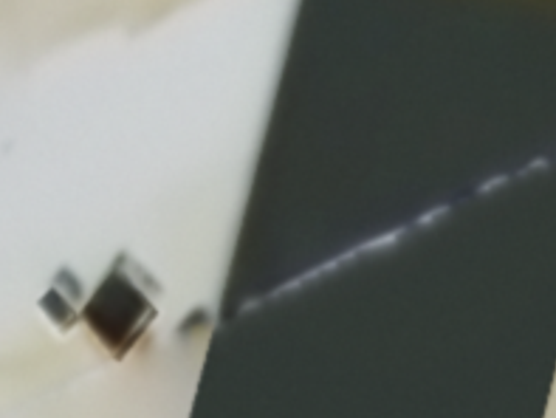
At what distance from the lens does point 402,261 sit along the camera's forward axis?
2.463ft

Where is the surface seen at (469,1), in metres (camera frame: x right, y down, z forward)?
(0.033, -0.036, 0.759)

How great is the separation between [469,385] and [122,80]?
92mm

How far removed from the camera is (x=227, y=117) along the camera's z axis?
2.541 feet

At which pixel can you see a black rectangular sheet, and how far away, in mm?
[489,184], 748 mm

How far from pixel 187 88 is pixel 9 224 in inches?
1.60

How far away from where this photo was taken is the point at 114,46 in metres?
0.79

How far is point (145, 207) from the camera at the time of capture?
2.546 ft

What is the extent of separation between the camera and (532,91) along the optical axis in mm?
750

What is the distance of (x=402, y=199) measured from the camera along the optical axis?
2.474ft

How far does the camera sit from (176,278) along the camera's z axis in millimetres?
770

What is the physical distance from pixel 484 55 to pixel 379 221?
0.111 feet

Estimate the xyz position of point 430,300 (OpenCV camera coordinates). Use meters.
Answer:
(0.026, 0.016, 0.747)

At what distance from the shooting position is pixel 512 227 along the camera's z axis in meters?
0.74
